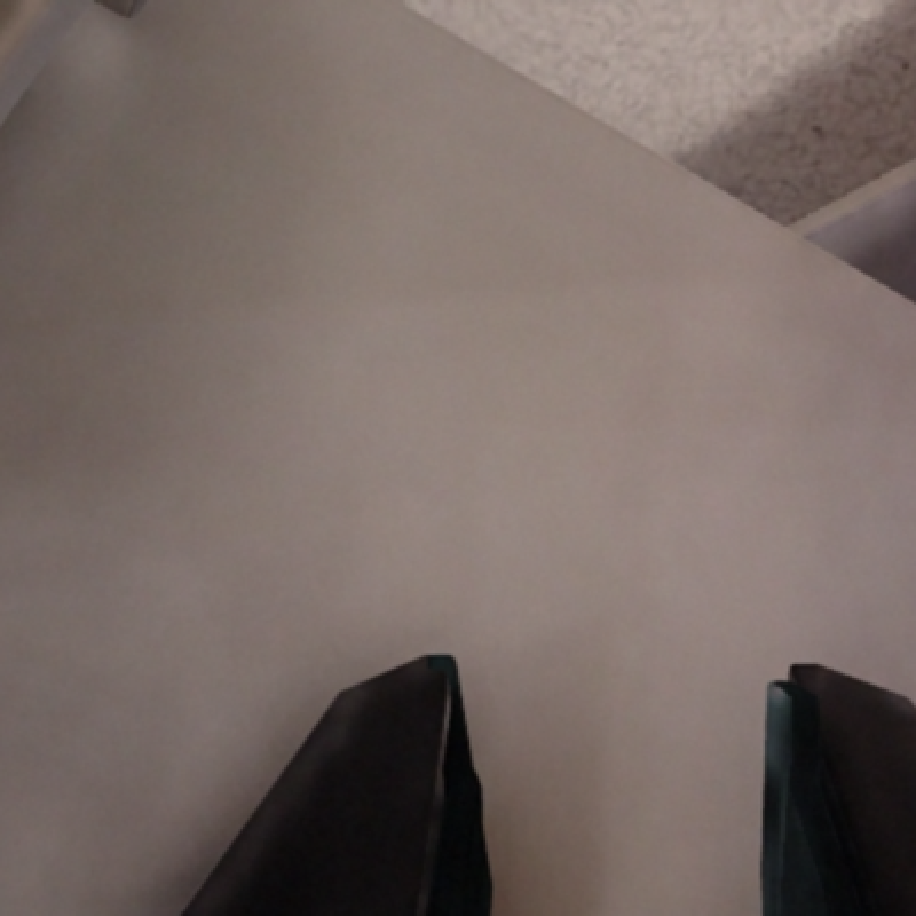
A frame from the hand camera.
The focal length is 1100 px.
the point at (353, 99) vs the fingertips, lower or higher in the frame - Higher.
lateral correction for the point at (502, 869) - Left.
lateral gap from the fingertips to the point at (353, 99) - 4.0 cm to the left.
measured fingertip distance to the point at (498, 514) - 4.8 cm.
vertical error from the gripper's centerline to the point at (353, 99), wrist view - 4.8 cm up.
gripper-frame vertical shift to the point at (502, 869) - 1.4 cm down.
